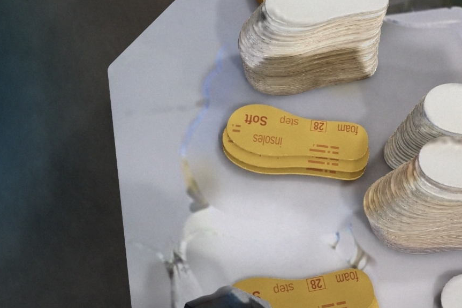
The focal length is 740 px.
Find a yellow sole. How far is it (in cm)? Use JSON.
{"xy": [260, 122], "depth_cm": 105.0}
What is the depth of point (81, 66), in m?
2.050
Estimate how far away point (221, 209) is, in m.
1.030
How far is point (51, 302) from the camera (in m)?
1.768
